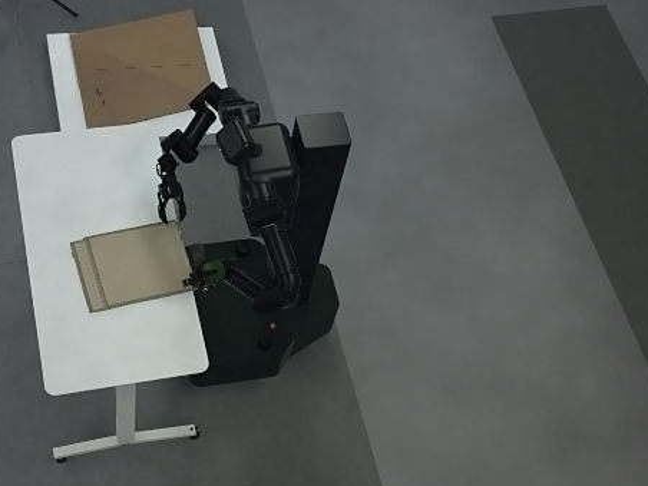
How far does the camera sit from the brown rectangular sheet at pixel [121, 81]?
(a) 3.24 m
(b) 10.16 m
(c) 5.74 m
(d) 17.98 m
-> c
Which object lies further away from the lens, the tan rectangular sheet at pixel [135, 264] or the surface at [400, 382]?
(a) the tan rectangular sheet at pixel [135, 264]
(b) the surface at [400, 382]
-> b
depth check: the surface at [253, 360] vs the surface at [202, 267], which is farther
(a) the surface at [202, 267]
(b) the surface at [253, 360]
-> b
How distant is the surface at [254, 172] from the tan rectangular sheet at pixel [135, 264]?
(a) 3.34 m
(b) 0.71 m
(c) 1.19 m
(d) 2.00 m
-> b
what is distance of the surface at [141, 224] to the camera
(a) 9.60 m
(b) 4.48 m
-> b
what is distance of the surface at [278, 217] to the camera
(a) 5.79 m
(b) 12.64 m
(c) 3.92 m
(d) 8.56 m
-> c
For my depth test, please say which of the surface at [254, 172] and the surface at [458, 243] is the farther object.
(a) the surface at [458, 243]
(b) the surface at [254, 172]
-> a
